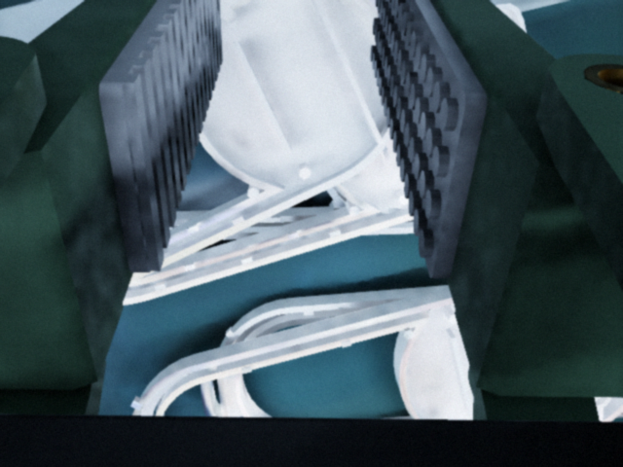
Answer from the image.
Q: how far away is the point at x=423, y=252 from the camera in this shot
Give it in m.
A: 0.067
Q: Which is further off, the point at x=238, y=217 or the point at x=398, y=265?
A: point at x=398, y=265
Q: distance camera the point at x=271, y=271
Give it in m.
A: 0.231
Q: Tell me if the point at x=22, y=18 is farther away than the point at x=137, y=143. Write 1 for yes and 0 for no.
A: 1
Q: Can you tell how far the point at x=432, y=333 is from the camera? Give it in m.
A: 0.218
